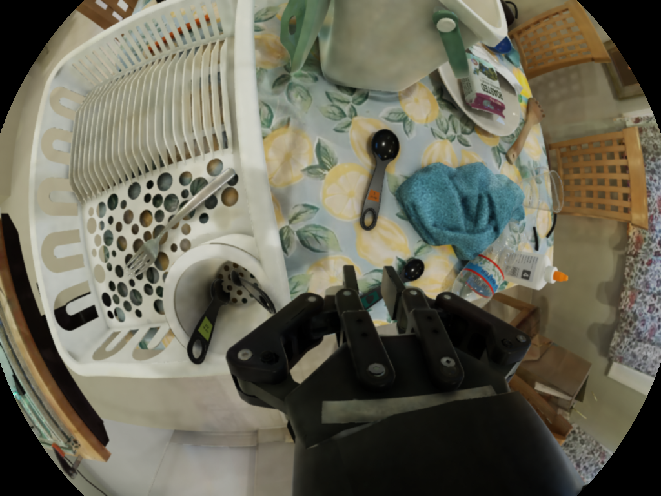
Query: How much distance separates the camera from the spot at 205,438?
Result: Roughly 0.988 m
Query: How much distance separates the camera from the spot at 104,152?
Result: Roughly 0.215 m
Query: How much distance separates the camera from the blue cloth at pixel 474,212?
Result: Roughly 0.298 m
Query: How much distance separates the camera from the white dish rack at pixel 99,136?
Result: Roughly 0.208 m
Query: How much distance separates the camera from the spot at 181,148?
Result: Roughly 0.252 m
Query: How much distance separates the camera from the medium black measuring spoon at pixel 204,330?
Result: Roughly 0.208 m
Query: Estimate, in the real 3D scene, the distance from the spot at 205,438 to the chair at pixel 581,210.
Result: Roughly 2.288 m
